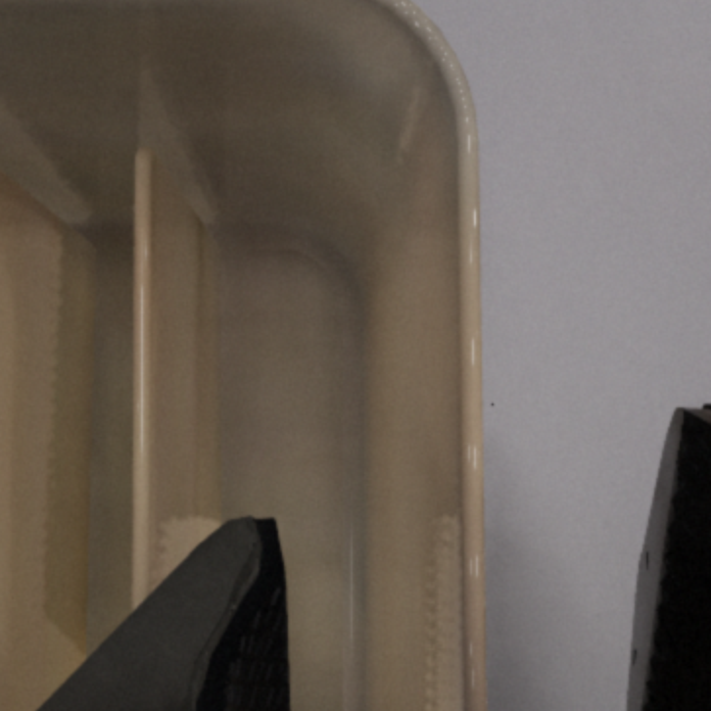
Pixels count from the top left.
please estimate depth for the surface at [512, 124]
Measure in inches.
8.1
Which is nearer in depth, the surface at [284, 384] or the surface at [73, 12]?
surface at [73, 12]
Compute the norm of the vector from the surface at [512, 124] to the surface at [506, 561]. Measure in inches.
3.6
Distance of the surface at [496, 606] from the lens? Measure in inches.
7.6
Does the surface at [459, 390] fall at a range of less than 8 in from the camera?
Yes
